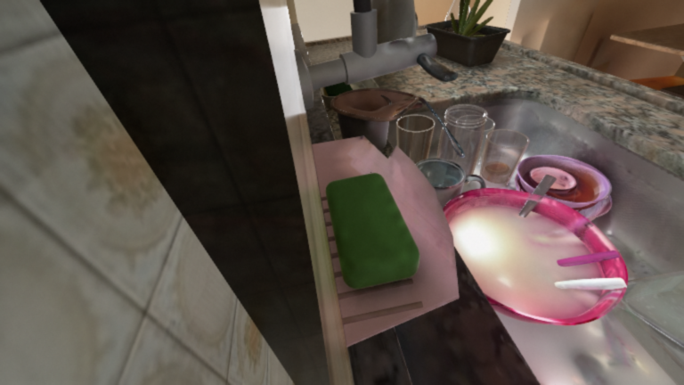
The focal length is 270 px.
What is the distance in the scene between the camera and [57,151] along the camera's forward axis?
0.143 metres

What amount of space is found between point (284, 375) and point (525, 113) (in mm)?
692

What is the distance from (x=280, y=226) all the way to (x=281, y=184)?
5.5cm

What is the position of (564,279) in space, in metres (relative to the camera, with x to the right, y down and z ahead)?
(0.251, 0.098, 0.310)

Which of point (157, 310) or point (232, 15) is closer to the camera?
point (232, 15)

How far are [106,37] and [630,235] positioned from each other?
0.626 metres

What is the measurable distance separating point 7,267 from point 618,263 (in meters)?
0.479

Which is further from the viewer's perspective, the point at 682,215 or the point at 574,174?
the point at 574,174

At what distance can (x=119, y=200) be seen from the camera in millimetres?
181

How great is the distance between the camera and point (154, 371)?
184mm

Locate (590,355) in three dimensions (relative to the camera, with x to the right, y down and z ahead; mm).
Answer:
(271, 177, 300)

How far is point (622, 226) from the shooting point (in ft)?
1.342

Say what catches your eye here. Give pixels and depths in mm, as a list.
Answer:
- small clear container (503,150): 454 mm
- white utensil (616,282): 284 mm
- dark planter tray (481,39): 589 mm

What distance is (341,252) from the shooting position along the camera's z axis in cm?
12.7

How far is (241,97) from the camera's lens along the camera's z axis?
199 millimetres

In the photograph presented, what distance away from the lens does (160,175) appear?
0.227 m

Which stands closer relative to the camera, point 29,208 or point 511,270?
point 29,208

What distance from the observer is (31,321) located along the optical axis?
0.117 m
